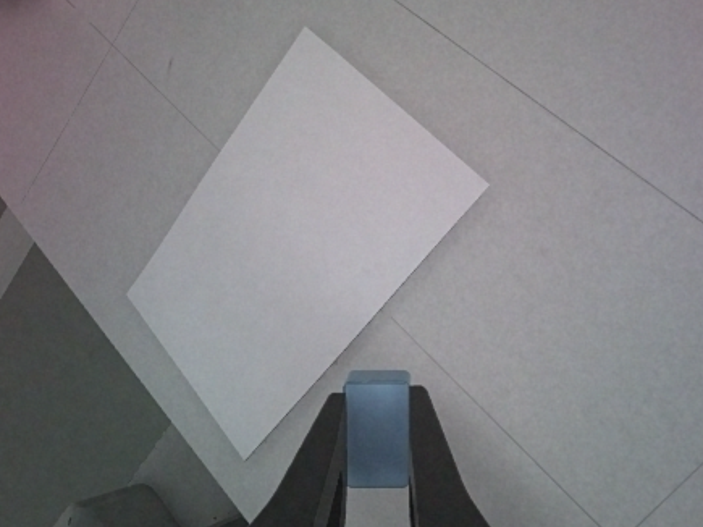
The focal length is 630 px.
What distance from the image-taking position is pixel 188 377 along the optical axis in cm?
27.6

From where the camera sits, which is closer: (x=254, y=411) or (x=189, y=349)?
(x=254, y=411)

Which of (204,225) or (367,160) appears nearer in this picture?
(367,160)

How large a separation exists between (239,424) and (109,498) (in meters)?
0.722

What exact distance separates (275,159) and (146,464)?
804 mm

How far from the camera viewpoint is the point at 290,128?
0.846 ft

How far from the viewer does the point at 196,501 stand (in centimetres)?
88.9

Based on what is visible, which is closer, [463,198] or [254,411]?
[463,198]

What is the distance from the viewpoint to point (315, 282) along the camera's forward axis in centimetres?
24.6

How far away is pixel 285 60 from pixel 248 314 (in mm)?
104

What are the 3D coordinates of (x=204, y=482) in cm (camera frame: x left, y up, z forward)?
(20.1, -30.1, 88.4)

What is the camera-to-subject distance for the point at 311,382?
24.4 centimetres

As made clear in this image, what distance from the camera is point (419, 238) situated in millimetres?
225

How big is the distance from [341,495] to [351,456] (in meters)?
0.011

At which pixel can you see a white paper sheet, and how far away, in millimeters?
(243,251), 266 millimeters

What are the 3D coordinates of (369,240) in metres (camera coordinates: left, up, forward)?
(-0.007, 0.009, 0.236)

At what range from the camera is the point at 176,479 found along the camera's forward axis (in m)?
0.910

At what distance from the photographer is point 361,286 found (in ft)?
0.774
